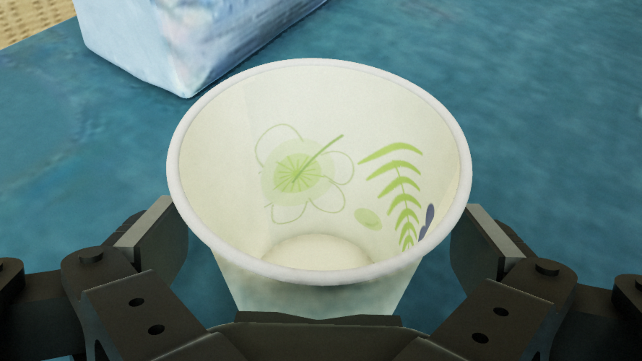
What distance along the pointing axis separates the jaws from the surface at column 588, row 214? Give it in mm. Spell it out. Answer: Forty-three millimetres.
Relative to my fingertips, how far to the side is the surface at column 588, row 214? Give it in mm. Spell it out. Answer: Right by one hundred sixteen millimetres.
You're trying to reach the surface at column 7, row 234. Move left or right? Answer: Left.
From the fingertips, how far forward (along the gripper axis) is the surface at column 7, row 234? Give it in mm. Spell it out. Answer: Twenty-eight millimetres.
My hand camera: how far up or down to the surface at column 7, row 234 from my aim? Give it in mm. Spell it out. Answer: Down by nineteen millimetres.
